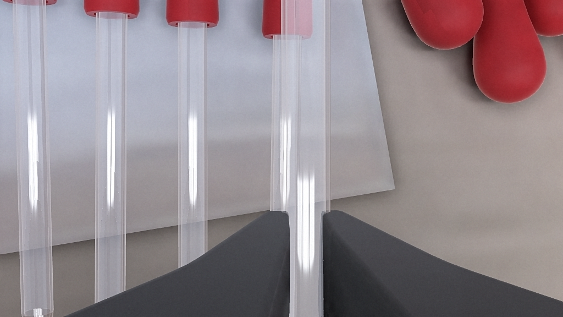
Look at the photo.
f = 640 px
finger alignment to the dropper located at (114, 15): left: 35 mm, then up: 21 mm
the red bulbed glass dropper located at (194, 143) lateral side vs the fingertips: left
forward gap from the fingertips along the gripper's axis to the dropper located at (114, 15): 53 mm
